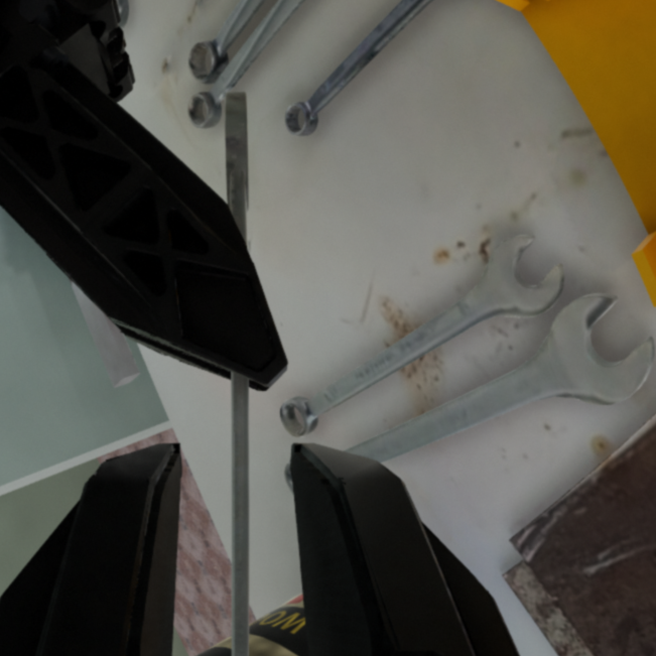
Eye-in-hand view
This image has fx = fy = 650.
1. So how far away from us is the spot at <220, 35> in this picture?
about 11.0 inches
2. So how far away from us is the spot at <546, 558> in this picture?
about 8.9 inches
3. So how far away from us is the spot at <63, 86> in this picture?
about 4.4 inches
4. So how far away from us is the spot at <360, 50> in this picture?
about 9.1 inches
5. So how far away from us is the spot at <463, 652> in this picture?
about 1.8 inches
